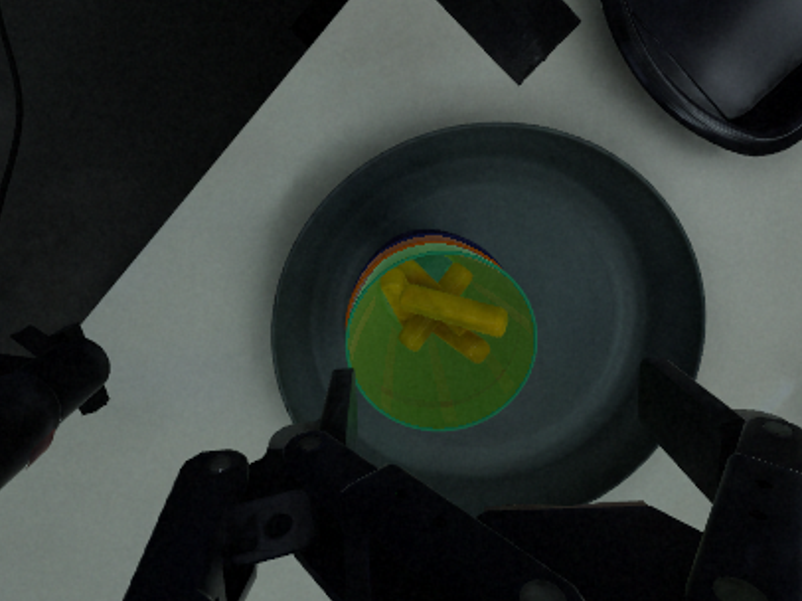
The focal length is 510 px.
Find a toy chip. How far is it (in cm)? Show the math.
Pixel: (407, 299)
Edge pixels: (401, 294), (507, 324)
Size in the image = sqrt((507 - 401)^2 + (324 - 294)^2) = 110 px
True size: about 5.0 cm
Depth = focal length * true size / size in the image = 510 * 5.0 / 110 = 23.2 cm
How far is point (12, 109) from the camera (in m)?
1.063
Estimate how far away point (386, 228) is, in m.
0.312
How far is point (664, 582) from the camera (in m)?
0.076
